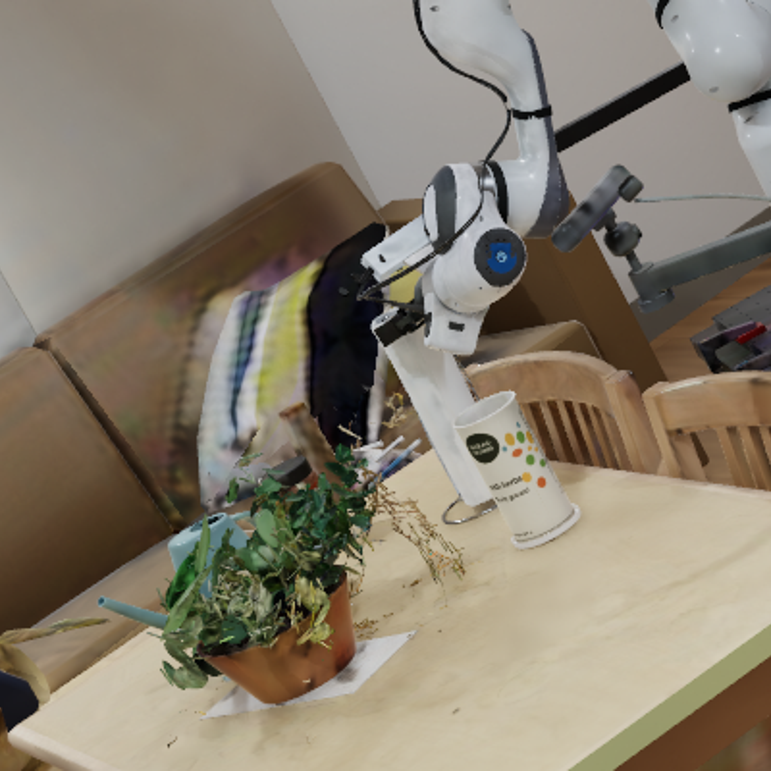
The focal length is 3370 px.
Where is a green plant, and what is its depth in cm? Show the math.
Position in the image: (293, 583)
Edges: (164, 676), (396, 497)
Apparent size = √((396 - 164)² + (676 - 497)²) = 293 px
Actual size ≈ 36.5 cm
Depth = focal length · actual size / apparent size = 3370 · 36.5 / 293 = 419.8 cm
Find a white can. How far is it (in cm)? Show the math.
Position in the image: (490, 446)
Edges: (479, 401), (547, 533)
Apparent size = √((547 - 479)² + (533 - 401)²) = 148 px
Actual size ≈ 19.0 cm
Depth = focal length · actual size / apparent size = 3370 · 19.0 / 148 = 432.6 cm
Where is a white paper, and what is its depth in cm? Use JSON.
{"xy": [374, 660], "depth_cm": 411.5}
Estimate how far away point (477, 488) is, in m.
4.456
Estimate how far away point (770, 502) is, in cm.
395.0
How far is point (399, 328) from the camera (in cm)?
430.3
